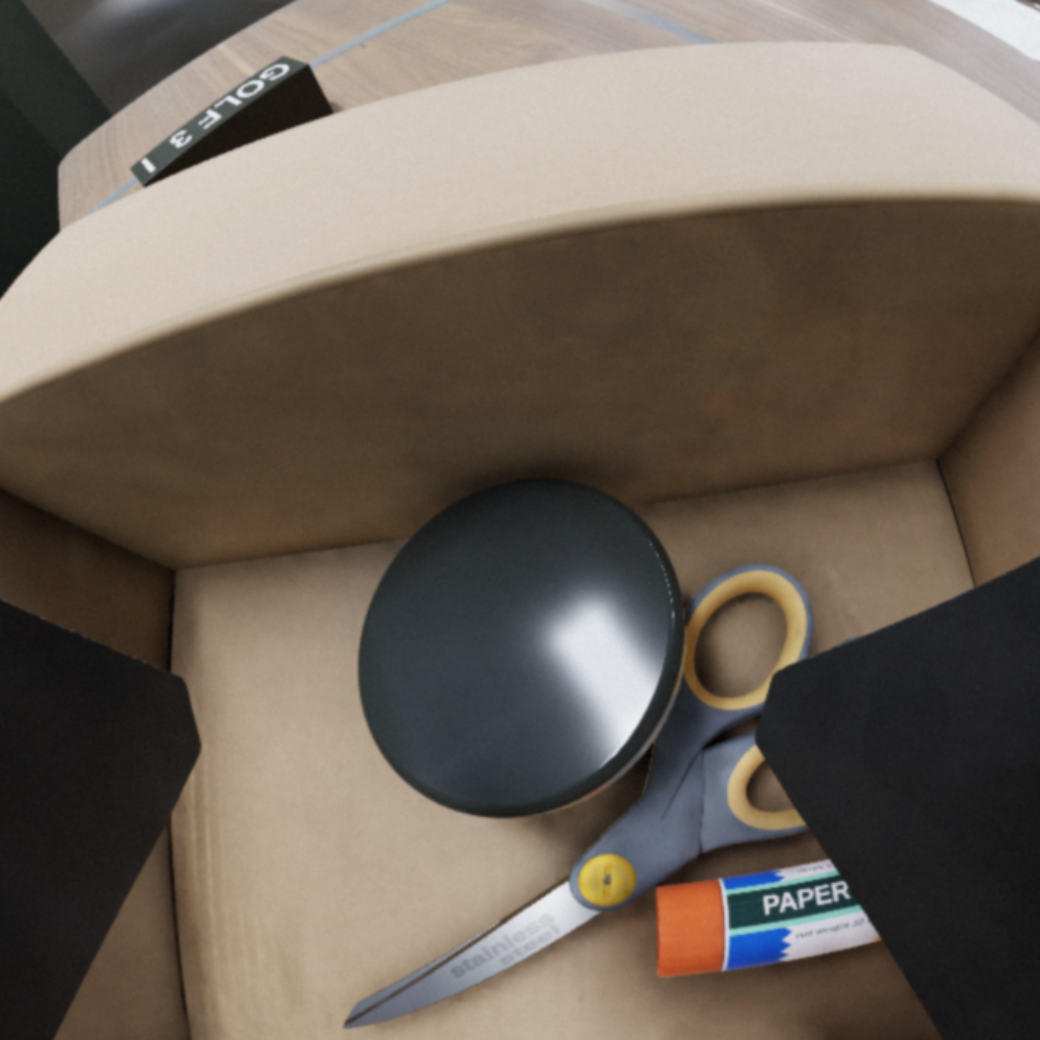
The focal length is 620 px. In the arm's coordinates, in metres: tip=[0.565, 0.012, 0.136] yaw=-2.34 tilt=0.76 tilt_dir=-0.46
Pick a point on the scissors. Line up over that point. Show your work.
Scissors: at (698, 811)
Where the gripper would land: (549, 734)
Error right in the picture: about 0.036 m
Error up in the picture: about -0.025 m
Picture right, in the arm's axes = (cos(yaw), sin(yaw)) = (cos(-2.34), sin(-2.34)) = (-0.696, -0.718)
Picture up, in the arm's axes = (-sin(yaw), cos(yaw)) = (0.718, -0.696)
Move = error right * picture right + error up * picture up = 0.036 * (-0.696, -0.718) + (-0.025) * (0.718, -0.696) = (-0.043, -0.008) m
Target = tip + move = (0.565, 0.012) + (-0.043, -0.008) = (0.522, 0.004) m
Distance to move = sqrt((-0.043)^2 + (-0.008)^2) = 0.044 m
Lined up to begin with (within 0.02 m)? 0.044 >= 0.02, so no
